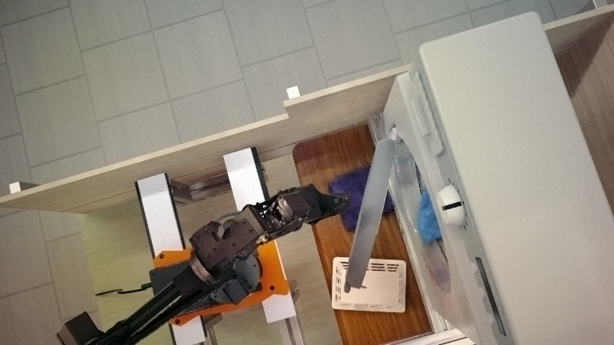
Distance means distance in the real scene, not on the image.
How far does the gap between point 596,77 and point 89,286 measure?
5.908 feet

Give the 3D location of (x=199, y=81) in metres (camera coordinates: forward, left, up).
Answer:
(2.003, 0.425, 0.359)

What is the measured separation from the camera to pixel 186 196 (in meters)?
1.116

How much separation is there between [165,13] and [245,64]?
39.2 cm

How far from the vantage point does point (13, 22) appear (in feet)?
6.838

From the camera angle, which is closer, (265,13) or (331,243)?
(331,243)

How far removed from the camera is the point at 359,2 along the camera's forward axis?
2001 mm

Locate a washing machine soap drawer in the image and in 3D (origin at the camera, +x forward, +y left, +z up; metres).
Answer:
[427, 124], at (0.622, -0.148, 0.058)

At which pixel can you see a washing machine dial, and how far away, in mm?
[447, 207], 593 mm

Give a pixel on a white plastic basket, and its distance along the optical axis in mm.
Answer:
[387, 294], 954 mm

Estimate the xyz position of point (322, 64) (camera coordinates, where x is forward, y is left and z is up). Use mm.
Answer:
(1980, -61, 424)

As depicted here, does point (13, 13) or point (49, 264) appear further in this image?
point (13, 13)

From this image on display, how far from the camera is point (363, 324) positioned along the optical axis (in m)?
1.013

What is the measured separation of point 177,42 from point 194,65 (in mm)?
120

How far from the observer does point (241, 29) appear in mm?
2019

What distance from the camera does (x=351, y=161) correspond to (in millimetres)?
1054

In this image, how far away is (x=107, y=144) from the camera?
199.6 centimetres

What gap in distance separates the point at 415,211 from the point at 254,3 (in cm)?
137.7

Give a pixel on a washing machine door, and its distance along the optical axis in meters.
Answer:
[381, 156], 0.743 meters

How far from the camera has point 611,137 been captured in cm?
89.1

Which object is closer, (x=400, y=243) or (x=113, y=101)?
(x=400, y=243)
